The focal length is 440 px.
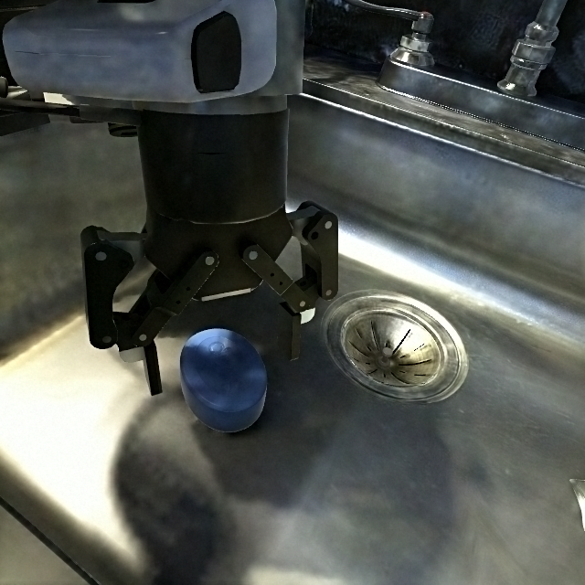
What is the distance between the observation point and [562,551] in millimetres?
263

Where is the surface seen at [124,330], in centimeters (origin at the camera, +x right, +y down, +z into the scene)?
(-9.1, 2.1, 24.0)

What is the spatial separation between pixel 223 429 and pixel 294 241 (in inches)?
9.48

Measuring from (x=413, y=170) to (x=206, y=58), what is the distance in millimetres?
306

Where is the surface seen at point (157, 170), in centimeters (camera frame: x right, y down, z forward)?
(-6.1, -5.6, 20.1)

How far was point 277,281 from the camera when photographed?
256mm

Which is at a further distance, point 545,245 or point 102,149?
point 545,245

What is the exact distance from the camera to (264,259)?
0.806ft

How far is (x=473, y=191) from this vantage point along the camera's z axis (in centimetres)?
39.2

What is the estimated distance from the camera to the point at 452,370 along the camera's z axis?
367 millimetres

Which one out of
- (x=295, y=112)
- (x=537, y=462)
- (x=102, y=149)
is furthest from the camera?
(x=295, y=112)

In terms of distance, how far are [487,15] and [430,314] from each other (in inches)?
11.73

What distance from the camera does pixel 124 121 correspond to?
0.640 feet

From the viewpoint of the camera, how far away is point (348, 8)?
49.0cm

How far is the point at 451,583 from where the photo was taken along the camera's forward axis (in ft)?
0.793

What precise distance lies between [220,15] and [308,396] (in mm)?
248

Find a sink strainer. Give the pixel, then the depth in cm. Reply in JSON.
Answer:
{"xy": [418, 359], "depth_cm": 39.7}

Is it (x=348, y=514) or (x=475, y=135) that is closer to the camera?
(x=348, y=514)
